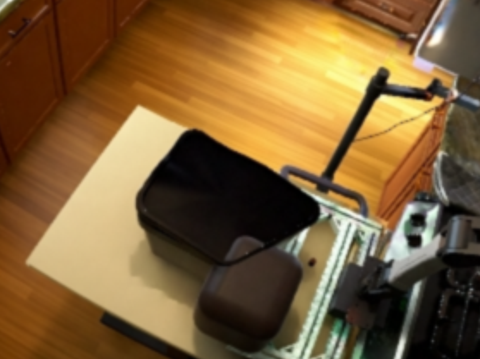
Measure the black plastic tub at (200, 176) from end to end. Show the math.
Actual span ~ 34.4 cm
Opposite edges: (159, 163), (283, 242)
Apparent span = sqrt((283 - 159)**2 + (242 - 163)**2) = 147 px
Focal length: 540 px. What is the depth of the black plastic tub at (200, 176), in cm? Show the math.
Depth = focal length * actual span / apparent span = 540 * 34.4 / 147 = 126.4 cm
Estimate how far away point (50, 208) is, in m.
2.195
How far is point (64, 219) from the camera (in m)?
1.357
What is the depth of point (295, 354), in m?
1.236
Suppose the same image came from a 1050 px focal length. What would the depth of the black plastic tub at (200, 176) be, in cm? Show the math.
Depth = focal length * actual span / apparent span = 1050 * 34.4 / 147 = 245.7 cm
